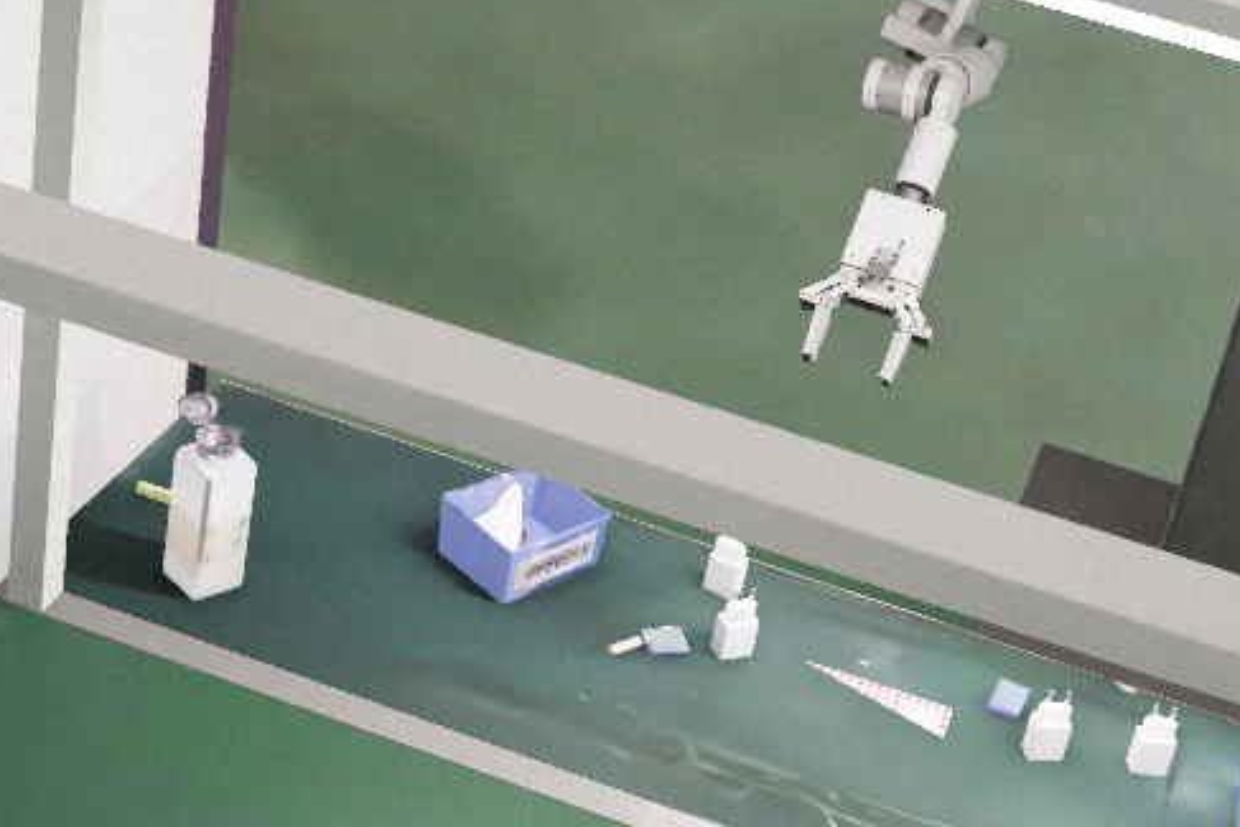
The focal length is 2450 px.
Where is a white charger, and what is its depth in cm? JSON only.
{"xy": [1040, 734], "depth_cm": 245.9}
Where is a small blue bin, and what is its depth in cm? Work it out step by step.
Pixel: (561, 517)
Edge pixels: (448, 557), (597, 504)
Span in the image = √((597 - 448)² + (557 - 504)²) = 158 px
True span ≈ 16.7 cm
Distance = focal length · true span / span in the image = 2450 · 16.7 / 158 = 259.0 cm
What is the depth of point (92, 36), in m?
2.121
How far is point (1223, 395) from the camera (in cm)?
323.0
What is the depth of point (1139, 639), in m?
1.185
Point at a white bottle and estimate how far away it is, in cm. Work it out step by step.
Pixel: (210, 553)
Edge pixels: (168, 518), (249, 527)
Span in the image = √((249 - 168)² + (527 - 518)²) = 81 px
True span ≈ 8.0 cm
Distance = focal length · true span / span in the image = 2450 · 8.0 / 81 = 242.0 cm
